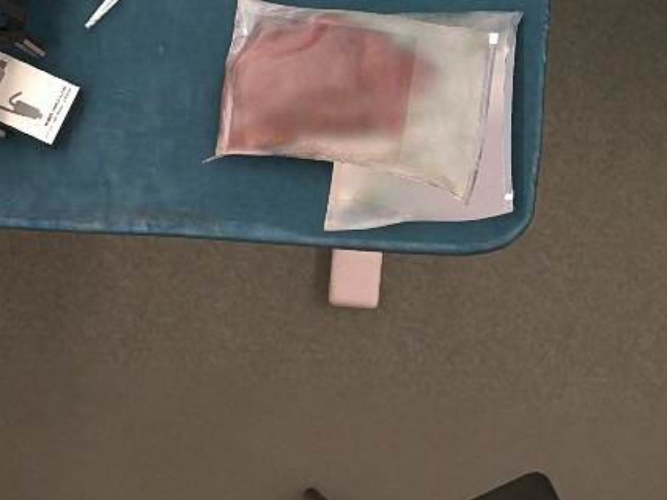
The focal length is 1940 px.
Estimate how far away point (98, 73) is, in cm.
205.0
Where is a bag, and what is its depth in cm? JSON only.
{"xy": [280, 90], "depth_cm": 197.6}
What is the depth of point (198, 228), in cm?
201.9
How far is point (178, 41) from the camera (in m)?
2.051
